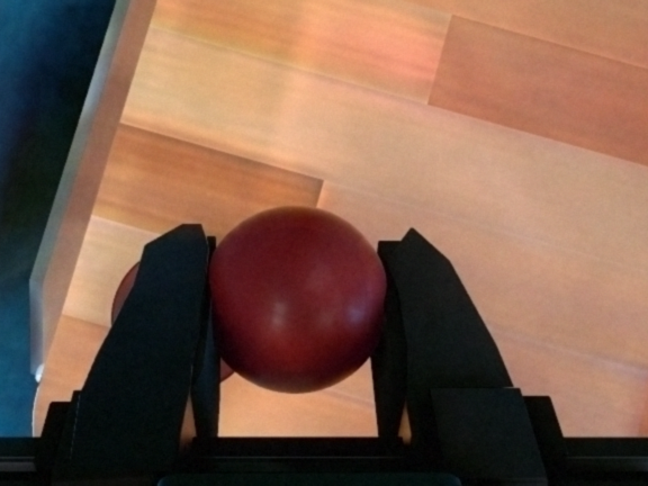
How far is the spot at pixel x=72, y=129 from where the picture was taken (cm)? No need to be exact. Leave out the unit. 32
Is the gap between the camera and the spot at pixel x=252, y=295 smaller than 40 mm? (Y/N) N.
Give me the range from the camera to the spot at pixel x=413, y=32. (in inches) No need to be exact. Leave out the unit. 9
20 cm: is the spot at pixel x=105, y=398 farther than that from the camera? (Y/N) N.
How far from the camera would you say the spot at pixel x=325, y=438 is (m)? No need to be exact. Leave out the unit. 0.10
